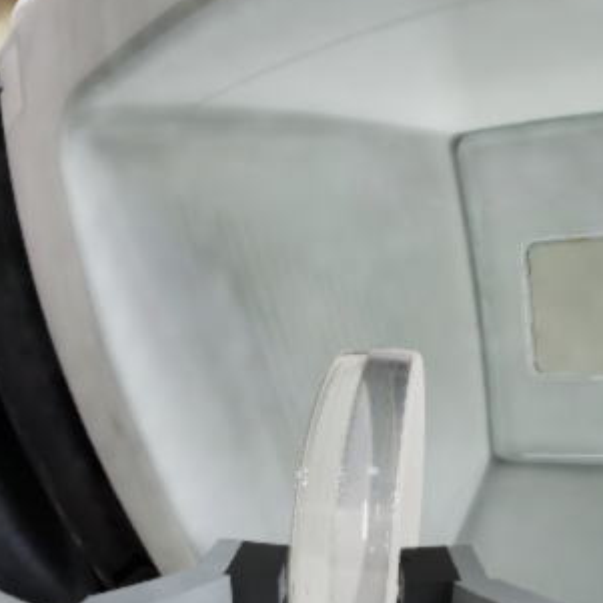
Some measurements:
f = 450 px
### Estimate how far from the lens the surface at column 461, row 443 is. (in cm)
about 26.8 cm

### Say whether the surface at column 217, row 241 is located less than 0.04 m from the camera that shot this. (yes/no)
no

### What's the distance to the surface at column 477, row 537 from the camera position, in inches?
about 10.2 in

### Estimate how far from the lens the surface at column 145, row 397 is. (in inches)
about 3.5 in

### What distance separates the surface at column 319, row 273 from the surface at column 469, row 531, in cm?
about 23.7 cm

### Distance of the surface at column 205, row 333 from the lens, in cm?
about 10.5 cm

